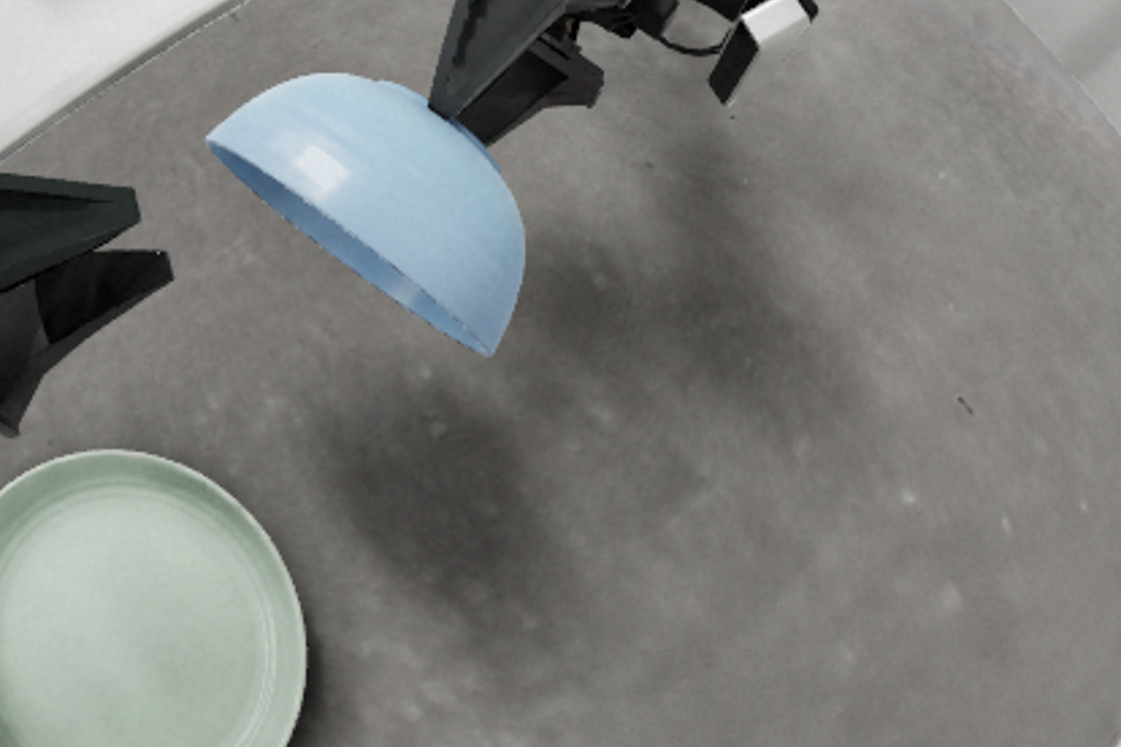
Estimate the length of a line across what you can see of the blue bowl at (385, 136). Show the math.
Actual span ≈ 11.1 cm
Edges: (266, 92), (522, 283)
Span in the image = √((522 − 266)² + (283 − 92)²) = 319 px
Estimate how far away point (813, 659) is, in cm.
42.8
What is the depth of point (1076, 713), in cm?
42.1
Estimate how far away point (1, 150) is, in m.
0.485
